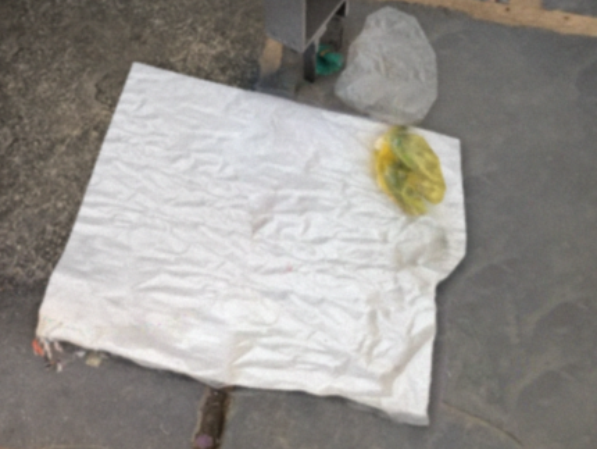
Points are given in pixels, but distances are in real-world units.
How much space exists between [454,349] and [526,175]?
215 mm

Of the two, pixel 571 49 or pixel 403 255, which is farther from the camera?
pixel 571 49

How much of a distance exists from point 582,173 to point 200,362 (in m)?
0.448

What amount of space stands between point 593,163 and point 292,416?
422 millimetres

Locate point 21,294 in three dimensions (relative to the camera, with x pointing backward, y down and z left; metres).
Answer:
(-0.696, 0.067, 0.269)

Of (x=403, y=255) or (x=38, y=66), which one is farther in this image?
(x=38, y=66)

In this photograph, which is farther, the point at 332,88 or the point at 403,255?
the point at 332,88

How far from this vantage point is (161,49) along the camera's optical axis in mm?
833

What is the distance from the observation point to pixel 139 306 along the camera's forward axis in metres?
0.672

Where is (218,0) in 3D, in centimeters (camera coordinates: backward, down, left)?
(-86.8, -27.3, 9.7)

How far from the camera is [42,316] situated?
66.0 cm

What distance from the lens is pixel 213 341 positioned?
2.179ft

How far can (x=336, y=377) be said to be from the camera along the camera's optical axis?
25.23 inches

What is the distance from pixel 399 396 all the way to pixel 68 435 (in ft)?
0.968

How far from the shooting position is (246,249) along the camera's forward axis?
27.85 inches

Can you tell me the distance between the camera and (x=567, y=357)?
664 mm

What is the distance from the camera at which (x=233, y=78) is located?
0.814m
